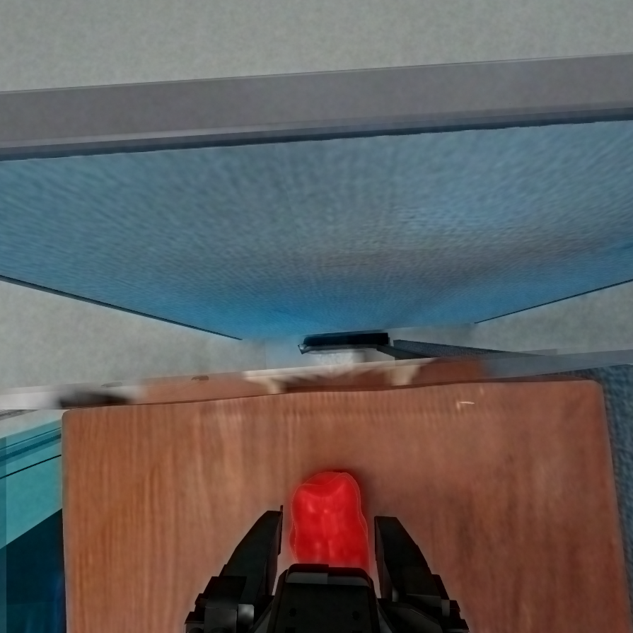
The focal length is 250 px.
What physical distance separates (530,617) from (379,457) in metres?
0.15

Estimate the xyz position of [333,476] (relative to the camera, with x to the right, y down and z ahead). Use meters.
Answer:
(0.013, 0.109, 0.170)

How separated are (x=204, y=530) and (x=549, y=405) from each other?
265 millimetres

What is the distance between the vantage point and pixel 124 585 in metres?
0.18

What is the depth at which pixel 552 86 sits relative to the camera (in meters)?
0.11

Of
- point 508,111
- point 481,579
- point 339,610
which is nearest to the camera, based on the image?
point 339,610

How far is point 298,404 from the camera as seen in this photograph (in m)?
0.18

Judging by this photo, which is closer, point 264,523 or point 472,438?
point 264,523

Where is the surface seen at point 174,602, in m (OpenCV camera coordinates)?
(-0.098, 0.201, 0.181)

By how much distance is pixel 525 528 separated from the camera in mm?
170

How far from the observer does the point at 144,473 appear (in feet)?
0.62

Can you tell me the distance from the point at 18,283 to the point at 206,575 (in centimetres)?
32.6

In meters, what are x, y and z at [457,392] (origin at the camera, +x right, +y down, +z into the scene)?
(0.106, 0.057, 0.179)

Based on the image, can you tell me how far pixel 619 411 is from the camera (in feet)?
0.55

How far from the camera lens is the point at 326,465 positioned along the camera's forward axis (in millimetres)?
181

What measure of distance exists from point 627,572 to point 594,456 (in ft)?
0.28

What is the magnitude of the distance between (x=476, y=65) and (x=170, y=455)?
0.951ft

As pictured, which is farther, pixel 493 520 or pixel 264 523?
pixel 493 520

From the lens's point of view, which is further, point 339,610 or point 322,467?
point 322,467

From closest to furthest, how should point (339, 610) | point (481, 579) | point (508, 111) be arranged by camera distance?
1. point (339, 610)
2. point (508, 111)
3. point (481, 579)

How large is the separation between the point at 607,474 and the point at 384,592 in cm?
19.8

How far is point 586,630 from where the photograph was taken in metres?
0.16

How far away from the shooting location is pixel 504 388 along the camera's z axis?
17.7cm
